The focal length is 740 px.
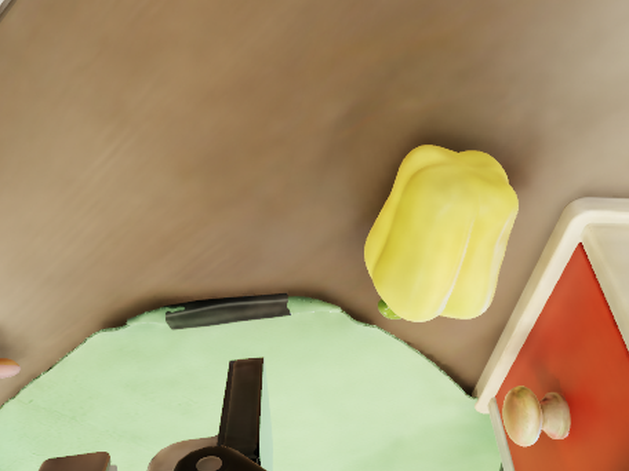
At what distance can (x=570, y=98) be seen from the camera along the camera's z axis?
0.814 feet

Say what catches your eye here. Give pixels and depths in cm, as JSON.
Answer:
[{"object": "yellow bell pepper", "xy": [425, 259], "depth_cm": 24.5}]

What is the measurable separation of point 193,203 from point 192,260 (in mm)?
32

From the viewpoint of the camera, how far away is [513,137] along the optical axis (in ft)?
0.850

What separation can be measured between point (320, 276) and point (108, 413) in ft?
0.473

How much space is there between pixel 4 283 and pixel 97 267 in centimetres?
3.9

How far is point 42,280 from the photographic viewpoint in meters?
0.297

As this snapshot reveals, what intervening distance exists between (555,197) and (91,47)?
176 millimetres

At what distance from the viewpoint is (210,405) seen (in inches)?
14.65

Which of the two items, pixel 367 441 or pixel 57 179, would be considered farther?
pixel 367 441

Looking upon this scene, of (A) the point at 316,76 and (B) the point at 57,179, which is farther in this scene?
(B) the point at 57,179

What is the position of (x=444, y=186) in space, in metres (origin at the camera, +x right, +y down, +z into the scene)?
(0.041, -0.016, 0.234)

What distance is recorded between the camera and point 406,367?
358 millimetres

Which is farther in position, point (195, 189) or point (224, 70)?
point (195, 189)

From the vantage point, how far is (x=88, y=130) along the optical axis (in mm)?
244

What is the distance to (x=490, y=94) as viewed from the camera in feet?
0.803

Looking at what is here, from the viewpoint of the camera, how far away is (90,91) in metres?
0.233

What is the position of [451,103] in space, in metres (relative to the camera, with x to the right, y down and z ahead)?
(0.046, -0.044, 0.246)
